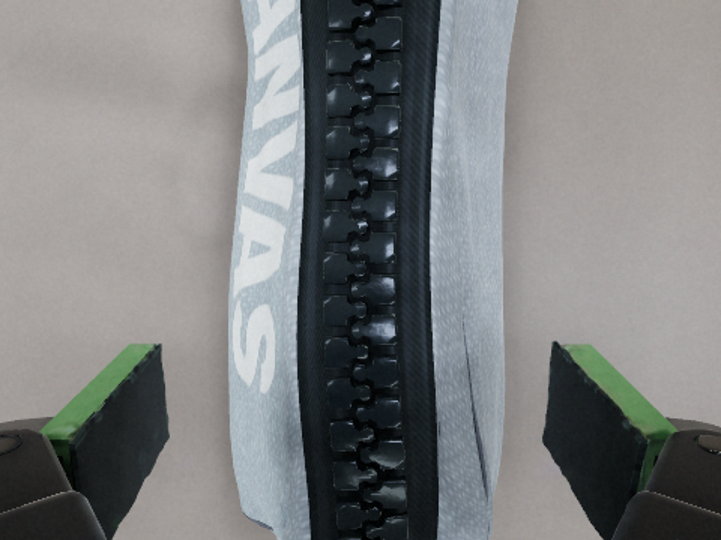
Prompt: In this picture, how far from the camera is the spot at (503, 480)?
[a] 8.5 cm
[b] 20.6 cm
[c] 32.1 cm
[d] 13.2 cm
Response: b

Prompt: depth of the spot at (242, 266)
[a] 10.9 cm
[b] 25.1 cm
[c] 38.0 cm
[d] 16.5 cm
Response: d

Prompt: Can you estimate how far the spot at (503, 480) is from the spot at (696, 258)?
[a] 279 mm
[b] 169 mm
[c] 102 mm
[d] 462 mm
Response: c

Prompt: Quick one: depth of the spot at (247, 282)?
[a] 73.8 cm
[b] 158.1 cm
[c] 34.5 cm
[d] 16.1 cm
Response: d

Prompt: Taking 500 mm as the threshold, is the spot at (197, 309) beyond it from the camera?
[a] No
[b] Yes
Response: a

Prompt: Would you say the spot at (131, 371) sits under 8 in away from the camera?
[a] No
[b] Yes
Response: b

